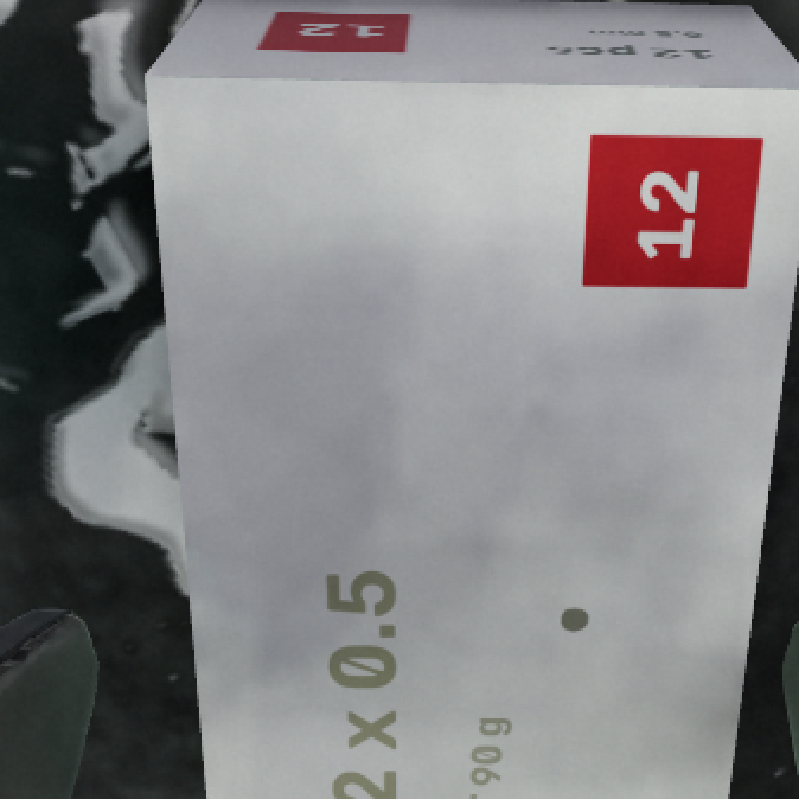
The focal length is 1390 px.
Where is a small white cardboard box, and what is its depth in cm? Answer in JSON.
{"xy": [392, 537], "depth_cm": 13.4}
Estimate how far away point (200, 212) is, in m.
0.119
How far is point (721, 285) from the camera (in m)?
0.123
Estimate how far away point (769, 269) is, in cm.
12.2
